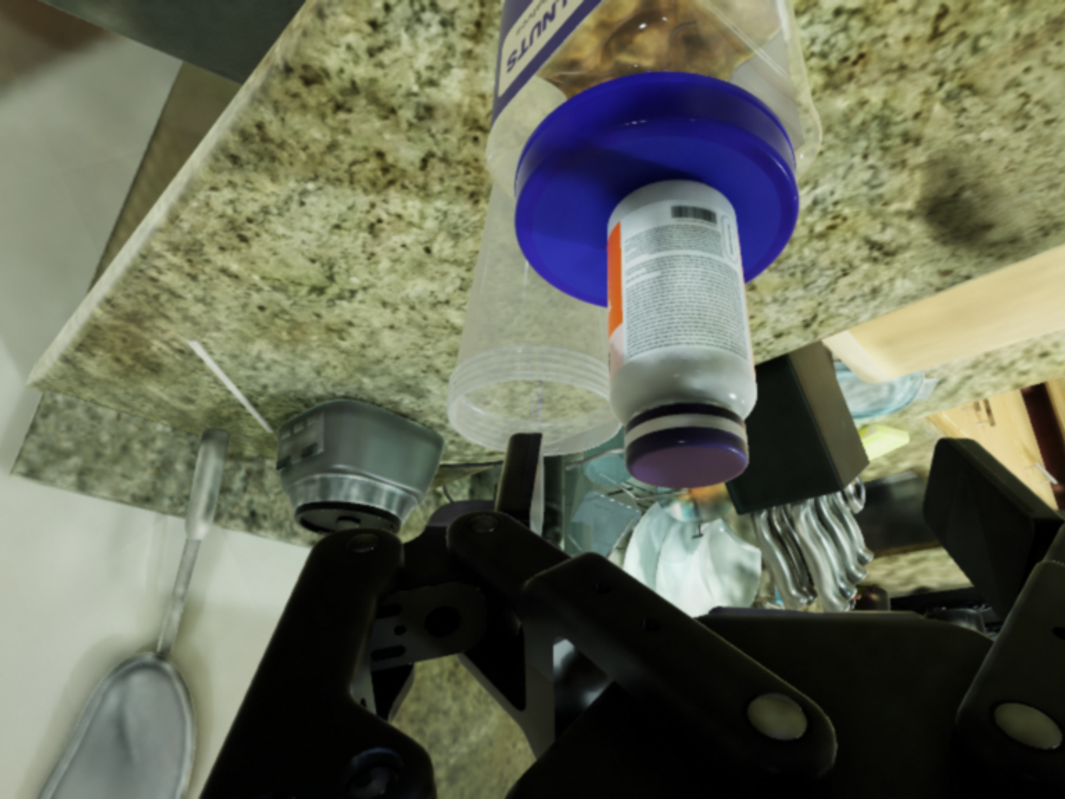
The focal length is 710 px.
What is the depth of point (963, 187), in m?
0.50
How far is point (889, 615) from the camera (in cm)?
10.1
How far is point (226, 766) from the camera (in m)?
0.07
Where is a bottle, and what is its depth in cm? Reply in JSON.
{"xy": [662, 286], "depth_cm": 23.8}
